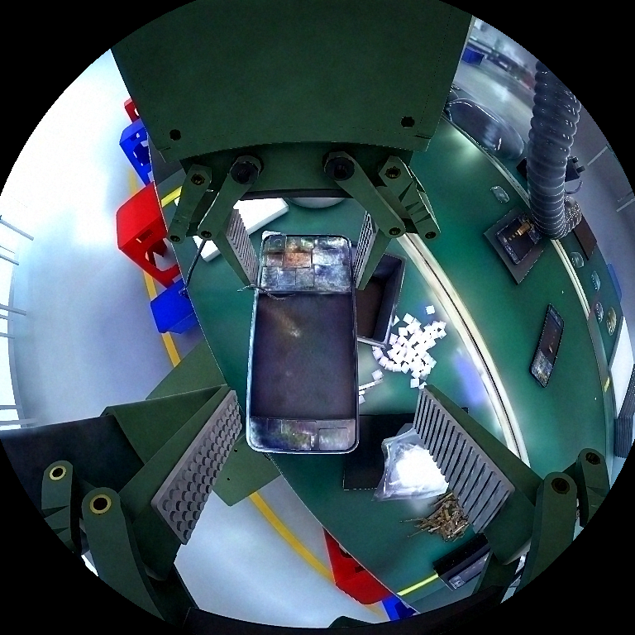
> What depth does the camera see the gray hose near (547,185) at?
Looks like 21.7 centimeters.
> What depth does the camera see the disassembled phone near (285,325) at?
Looks like 16.7 centimeters.
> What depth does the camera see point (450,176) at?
Looks like 38.5 centimeters.
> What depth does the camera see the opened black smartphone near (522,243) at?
Looks like 34.5 centimeters.
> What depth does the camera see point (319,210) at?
Looks like 36.6 centimeters.
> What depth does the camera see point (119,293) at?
Looks like 114.8 centimeters.
